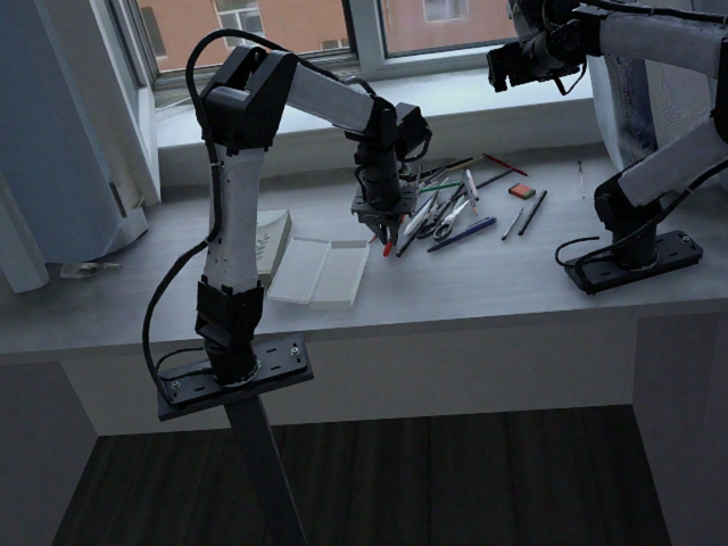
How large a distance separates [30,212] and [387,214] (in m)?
0.654

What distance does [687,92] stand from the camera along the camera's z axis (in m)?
1.291

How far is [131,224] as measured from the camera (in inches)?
58.69

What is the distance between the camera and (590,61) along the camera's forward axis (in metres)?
1.334

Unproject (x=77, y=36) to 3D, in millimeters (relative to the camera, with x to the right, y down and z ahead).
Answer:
(-418, -344, 1155)

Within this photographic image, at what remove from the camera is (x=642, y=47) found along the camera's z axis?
986mm

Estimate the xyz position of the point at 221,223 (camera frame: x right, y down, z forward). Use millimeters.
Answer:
(-182, -63, 1009)

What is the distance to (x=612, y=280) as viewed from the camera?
117.3 centimetres

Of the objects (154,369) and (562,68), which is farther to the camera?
(562,68)

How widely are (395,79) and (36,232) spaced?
778 mm

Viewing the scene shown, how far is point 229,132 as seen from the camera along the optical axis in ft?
3.172

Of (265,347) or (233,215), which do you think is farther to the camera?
(265,347)

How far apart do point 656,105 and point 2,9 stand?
1035 mm

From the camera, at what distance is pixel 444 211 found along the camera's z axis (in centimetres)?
139.2

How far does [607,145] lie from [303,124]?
58.0cm

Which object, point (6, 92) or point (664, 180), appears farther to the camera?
point (6, 92)

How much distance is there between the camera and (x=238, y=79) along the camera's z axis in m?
1.026
